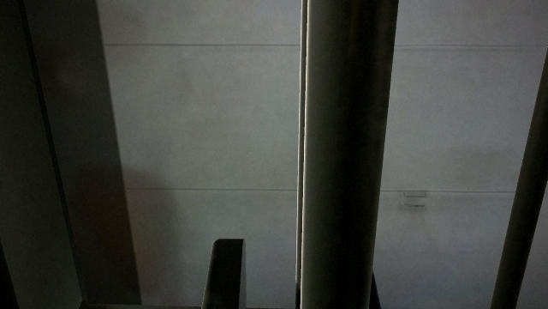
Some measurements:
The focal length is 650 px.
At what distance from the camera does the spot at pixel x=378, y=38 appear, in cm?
6.5 centimetres.
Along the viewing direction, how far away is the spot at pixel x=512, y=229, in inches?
9.2 inches or so.
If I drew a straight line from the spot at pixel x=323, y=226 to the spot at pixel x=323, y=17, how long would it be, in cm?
About 2.6 centimetres, straight-line.
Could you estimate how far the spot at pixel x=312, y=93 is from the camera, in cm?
I'd say 7.0 centimetres.
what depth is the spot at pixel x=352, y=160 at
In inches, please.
Maybe 2.8 inches.
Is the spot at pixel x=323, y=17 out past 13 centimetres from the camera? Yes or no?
No
